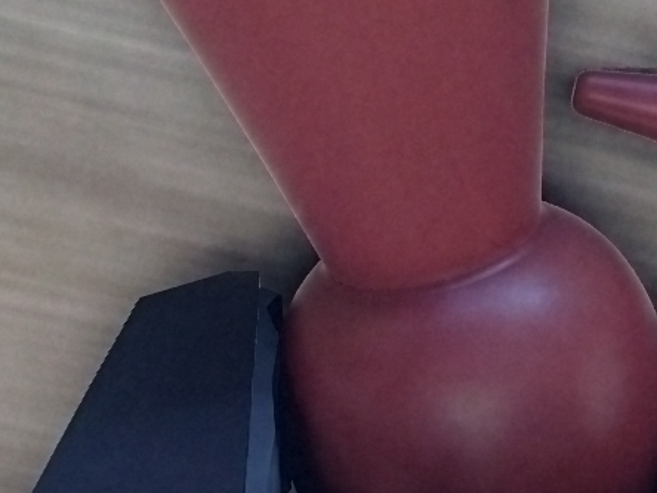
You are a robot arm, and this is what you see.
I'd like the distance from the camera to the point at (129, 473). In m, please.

0.115 m

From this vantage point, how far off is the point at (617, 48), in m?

0.144 m

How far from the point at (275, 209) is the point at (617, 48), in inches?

1.3 in

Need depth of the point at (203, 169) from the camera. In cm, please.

14.7 cm

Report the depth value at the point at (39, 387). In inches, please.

6.0 in

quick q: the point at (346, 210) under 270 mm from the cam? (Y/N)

Y

